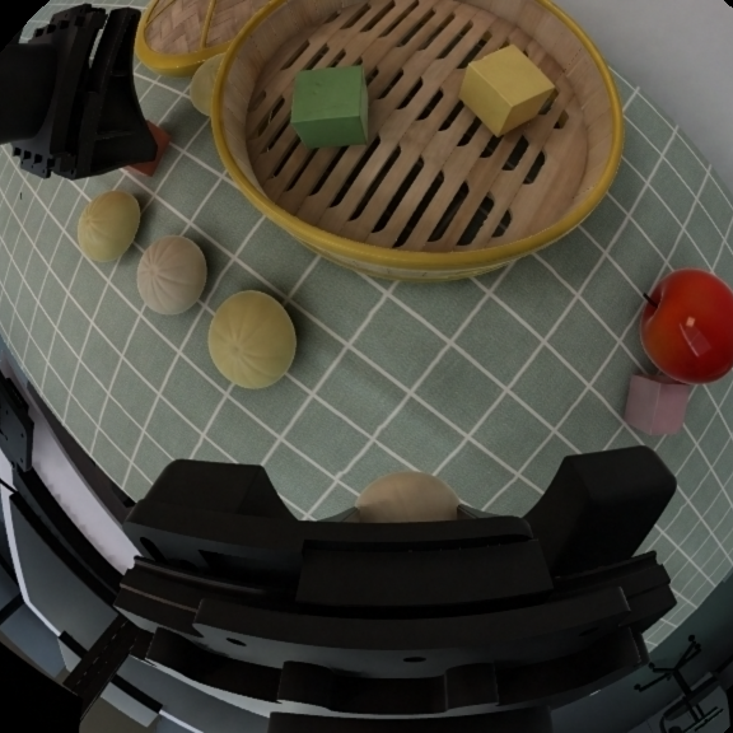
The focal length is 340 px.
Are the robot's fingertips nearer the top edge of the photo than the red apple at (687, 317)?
No.

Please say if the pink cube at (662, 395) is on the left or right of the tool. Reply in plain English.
The side of the gripper that the pink cube at (662, 395) is on is the right.

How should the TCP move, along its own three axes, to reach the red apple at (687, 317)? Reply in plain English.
Relative to the jaws and in their own frame, the red apple at (687, 317) is 15.3cm right, 9.3cm up and 2.9cm forward.

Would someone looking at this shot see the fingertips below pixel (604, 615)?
No.

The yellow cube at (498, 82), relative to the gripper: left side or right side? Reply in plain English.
With respect to the fingers, the yellow cube at (498, 82) is located on the right.

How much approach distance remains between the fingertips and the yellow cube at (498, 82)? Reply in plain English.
The yellow cube at (498, 82) lies ahead of the gripper tips, along the gripper axis, by 6.4cm.

